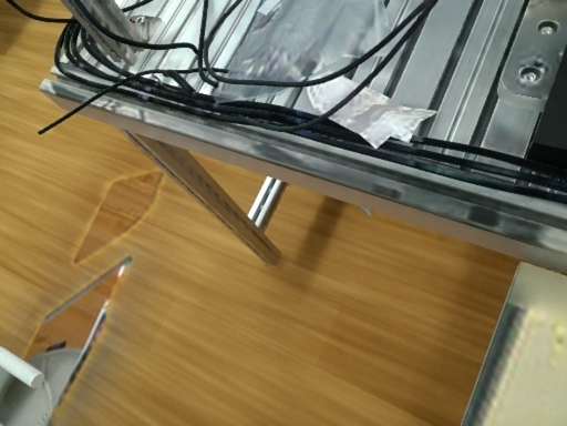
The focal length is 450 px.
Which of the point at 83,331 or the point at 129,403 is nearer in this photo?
the point at 129,403

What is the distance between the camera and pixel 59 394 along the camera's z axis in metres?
1.19

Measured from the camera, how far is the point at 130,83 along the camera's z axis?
1.523 ft

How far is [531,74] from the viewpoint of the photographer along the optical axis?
34.5cm

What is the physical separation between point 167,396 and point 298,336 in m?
0.36

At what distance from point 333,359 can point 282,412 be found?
16.3 centimetres

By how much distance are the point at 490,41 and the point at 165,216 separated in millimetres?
1079

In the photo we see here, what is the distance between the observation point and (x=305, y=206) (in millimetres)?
1203

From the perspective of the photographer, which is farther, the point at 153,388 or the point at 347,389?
the point at 153,388

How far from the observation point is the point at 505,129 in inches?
13.61

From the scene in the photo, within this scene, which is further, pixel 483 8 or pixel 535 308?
pixel 483 8

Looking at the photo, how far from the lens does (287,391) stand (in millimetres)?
1038

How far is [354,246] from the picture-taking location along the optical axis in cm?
112.4

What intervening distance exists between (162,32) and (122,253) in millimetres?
932

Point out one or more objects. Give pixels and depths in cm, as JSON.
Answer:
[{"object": "white tissue", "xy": [362, 114], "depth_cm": 36.4}, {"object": "black cable", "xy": [321, 119], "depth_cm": 36.8}]

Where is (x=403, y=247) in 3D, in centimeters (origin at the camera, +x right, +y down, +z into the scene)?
(28.9, 8.4, 109.0)

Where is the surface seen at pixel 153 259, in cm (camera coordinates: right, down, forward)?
(-36.5, 12.9, 127.1)

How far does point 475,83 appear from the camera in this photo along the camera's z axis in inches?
14.45
